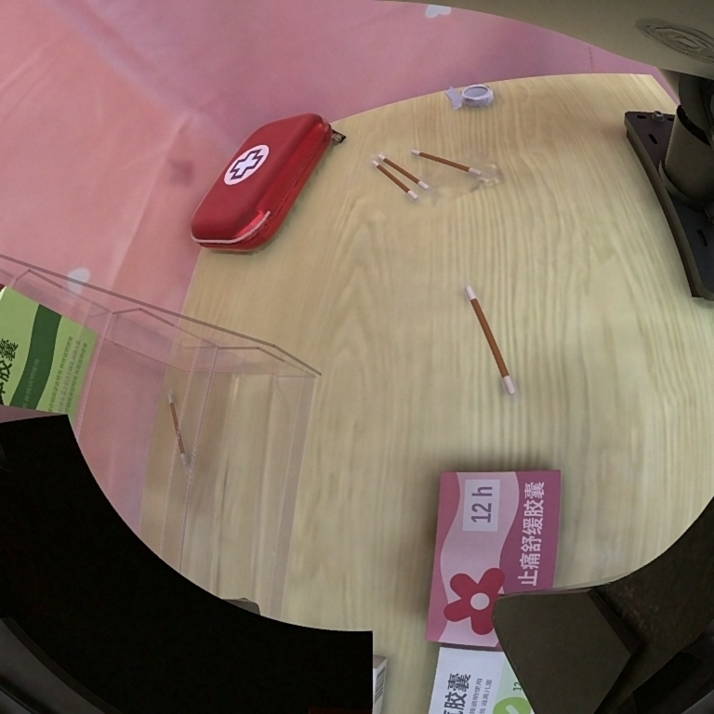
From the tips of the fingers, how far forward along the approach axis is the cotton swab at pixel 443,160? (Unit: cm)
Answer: 21.2
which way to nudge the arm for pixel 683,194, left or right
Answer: right
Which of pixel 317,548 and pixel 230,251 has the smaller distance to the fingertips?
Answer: pixel 317,548
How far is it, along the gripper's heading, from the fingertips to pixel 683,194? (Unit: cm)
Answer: 7.4
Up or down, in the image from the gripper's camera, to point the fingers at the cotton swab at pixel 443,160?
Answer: up
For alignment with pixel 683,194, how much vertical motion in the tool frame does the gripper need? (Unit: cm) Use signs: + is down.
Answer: -19.3
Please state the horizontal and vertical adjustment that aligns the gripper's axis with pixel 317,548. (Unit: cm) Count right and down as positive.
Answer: [-3.4, +6.1]
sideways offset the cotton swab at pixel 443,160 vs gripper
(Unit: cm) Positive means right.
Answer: +7.5
